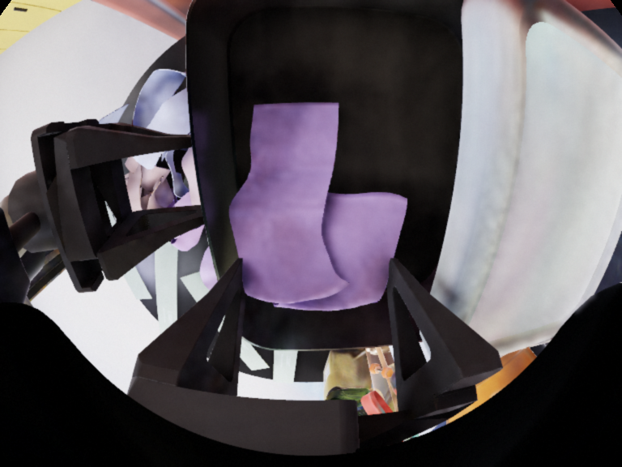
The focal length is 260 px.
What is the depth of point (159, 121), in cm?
24.7
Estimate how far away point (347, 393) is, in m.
0.469
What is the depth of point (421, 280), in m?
0.204
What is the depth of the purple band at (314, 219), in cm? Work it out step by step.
Actual size ≈ 10.1 cm
Opposite edges: (293, 308), (338, 123)
Apparent size = √((338 − 293)² + (308 − 123)²) = 190 px
Depth = focal length × actual size / apparent size = 260 × 10.1 / 190 = 13.8 cm
